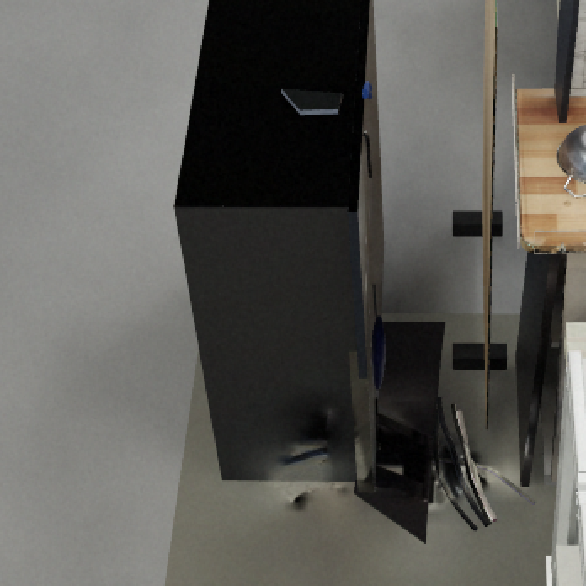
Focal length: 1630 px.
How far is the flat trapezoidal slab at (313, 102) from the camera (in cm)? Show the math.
Actual span: about 6.1 cm
Edges: (289, 101), (340, 105)
Span in the image = sqrt((340 - 289)^2 + (105 - 101)^2) = 51 px
Distance from the camera = focal length * actual span / span in the image = 1630 * 6.1 / 51 = 195.0 cm
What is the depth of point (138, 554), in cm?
213.2
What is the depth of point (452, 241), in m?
2.506
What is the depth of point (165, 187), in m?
2.613
